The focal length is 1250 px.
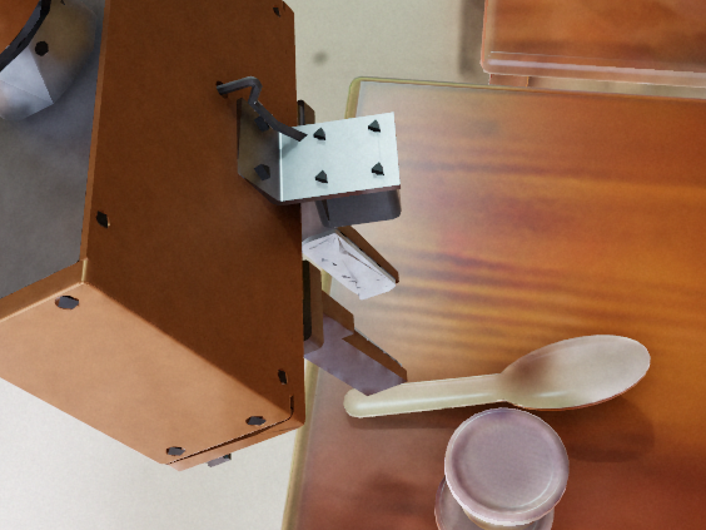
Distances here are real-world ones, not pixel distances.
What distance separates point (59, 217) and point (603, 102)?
34.3 centimetres

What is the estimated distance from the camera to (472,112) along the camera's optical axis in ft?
1.861

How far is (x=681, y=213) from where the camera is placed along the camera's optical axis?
0.533m

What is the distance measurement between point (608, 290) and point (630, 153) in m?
0.073

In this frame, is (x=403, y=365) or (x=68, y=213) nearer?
(x=68, y=213)

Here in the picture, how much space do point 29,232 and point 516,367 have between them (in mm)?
245

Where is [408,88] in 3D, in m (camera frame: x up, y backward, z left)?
(0.081, -0.576, -0.026)

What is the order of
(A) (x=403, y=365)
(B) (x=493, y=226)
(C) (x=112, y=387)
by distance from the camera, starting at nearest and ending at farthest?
1. (C) (x=112, y=387)
2. (A) (x=403, y=365)
3. (B) (x=493, y=226)

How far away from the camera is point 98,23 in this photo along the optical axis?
1.035ft

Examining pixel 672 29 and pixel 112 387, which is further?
pixel 672 29

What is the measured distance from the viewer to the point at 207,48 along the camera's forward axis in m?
0.352

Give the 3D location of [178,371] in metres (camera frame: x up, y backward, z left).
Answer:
(-0.025, -0.299, 0.042)

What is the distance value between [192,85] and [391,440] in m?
0.190

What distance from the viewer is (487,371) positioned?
1.617ft

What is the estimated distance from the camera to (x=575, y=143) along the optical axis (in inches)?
21.87

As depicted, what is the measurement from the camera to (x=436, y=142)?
55.8 centimetres

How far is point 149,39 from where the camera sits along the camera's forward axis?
327 mm
